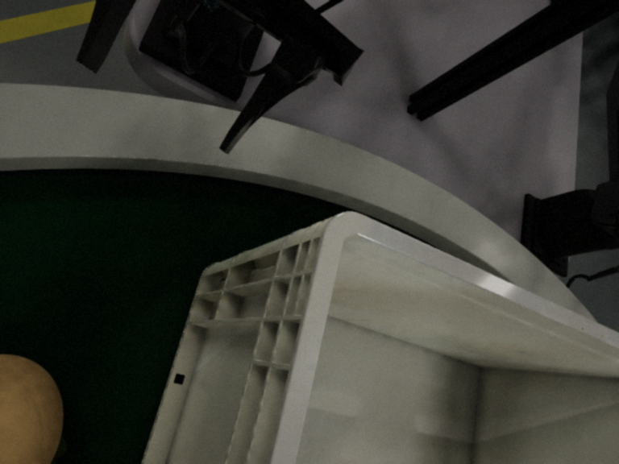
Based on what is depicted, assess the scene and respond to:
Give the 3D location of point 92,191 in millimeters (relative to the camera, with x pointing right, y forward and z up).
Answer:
(-190, 398, 36)

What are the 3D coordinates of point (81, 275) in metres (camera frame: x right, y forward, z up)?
(-0.191, 0.382, -0.036)

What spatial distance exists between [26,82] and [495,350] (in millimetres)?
1215

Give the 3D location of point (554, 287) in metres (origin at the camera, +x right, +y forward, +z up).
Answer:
(0.342, 0.635, -0.077)

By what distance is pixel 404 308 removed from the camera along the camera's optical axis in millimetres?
369

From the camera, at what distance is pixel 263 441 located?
0.222 m

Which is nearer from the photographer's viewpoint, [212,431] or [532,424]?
[212,431]

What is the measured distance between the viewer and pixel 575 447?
45.2 centimetres

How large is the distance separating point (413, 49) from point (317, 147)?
309 mm

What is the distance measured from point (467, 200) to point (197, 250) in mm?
422

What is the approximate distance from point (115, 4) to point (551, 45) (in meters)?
0.441

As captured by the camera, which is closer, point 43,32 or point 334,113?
point 334,113

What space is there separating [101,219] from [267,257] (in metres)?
0.162

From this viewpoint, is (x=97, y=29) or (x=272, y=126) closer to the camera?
(x=97, y=29)

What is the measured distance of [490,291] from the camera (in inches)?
11.22

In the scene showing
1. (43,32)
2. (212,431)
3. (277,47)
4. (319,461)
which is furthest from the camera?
(43,32)

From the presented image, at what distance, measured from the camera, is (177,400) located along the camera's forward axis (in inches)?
15.28

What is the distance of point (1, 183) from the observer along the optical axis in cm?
36.5

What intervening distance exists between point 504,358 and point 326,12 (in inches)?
18.95

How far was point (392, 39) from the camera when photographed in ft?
2.167

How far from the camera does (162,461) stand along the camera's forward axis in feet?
1.226

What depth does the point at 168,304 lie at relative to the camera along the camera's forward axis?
0.412m

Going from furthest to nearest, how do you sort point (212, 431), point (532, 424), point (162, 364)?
point (532, 424) > point (162, 364) > point (212, 431)
